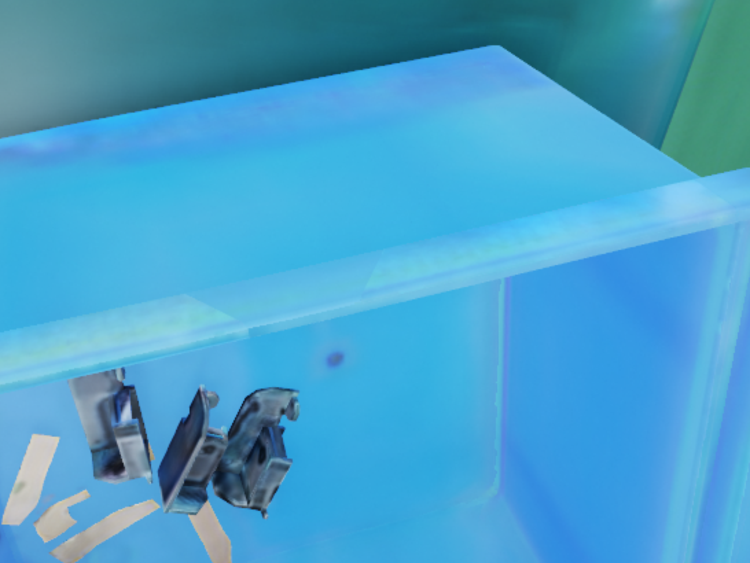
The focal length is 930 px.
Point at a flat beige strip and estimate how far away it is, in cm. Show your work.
Pixel: (106, 529)
Edge pixels: (59, 559), (152, 498)
Size in pixels = sqrt((152 - 59)**2 + (559 - 498)**2) = 111 px
Physical size ~ 2.2 cm
Distance = focal length * physical size / size in pixels = 930 * 2.2 / 111 = 18.4 cm
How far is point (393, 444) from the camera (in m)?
0.19
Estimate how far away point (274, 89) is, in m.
0.15
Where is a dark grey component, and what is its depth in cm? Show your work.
Pixel: (124, 456)
Edge pixels: (86, 437), (143, 422)
Size in pixels = sqrt((143 - 86)**2 + (437 - 422)**2) = 59 px
Physical size ~ 1.0 cm
Distance = focal length * physical size / size in pixels = 930 * 1.0 / 59 = 15.8 cm
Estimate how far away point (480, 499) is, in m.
0.20
